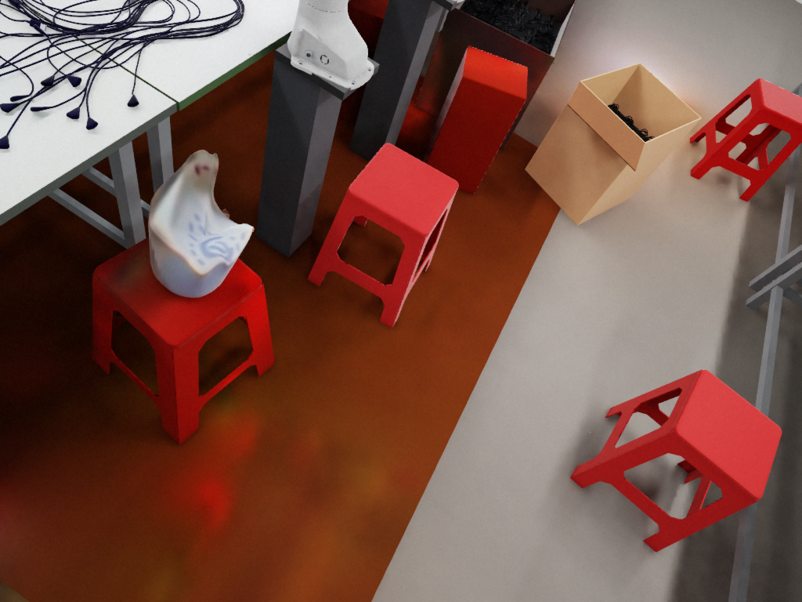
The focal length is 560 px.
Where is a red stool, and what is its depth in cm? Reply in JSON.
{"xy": [745, 436], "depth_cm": 153.7}
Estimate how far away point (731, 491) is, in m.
1.482
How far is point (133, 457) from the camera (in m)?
1.500
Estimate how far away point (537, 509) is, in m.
1.742
